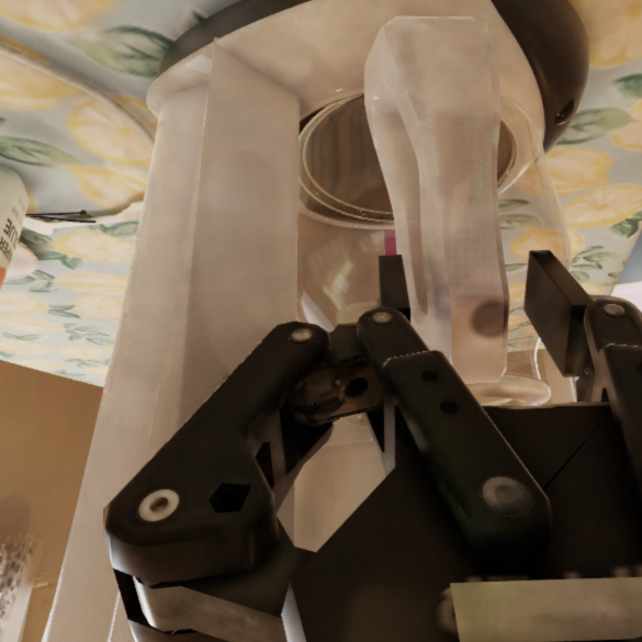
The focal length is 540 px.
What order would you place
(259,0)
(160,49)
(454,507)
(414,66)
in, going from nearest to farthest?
1. (454,507)
2. (414,66)
3. (259,0)
4. (160,49)

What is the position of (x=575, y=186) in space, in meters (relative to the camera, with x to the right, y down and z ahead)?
(0.210, -0.111, 0.409)

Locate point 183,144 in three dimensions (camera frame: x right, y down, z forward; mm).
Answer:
(-65, -85, 255)

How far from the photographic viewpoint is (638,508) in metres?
0.075

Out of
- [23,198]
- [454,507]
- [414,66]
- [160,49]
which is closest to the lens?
[454,507]

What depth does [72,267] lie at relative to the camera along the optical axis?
56.4 centimetres

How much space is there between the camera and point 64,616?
0.661 feet

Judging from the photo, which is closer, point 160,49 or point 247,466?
point 247,466

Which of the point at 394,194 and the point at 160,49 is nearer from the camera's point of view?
the point at 394,194

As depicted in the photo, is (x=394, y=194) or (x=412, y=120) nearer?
(x=412, y=120)

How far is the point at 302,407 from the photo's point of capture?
125 mm

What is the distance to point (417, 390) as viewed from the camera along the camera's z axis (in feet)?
0.309

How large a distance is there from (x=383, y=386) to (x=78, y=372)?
976mm

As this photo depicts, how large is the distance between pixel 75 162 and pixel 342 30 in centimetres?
24.6

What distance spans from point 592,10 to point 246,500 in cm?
29.1

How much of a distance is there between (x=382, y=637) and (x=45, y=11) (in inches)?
12.12

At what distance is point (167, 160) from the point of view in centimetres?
25.9

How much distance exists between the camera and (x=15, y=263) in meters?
0.510

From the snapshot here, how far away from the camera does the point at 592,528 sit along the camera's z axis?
0.246 ft

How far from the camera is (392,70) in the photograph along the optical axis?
0.553 feet

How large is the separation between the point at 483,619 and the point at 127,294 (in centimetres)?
21.4

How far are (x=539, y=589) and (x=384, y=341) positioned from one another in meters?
0.058

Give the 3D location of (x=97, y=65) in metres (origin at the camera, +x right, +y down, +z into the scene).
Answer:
(-0.124, -0.144, 0.297)
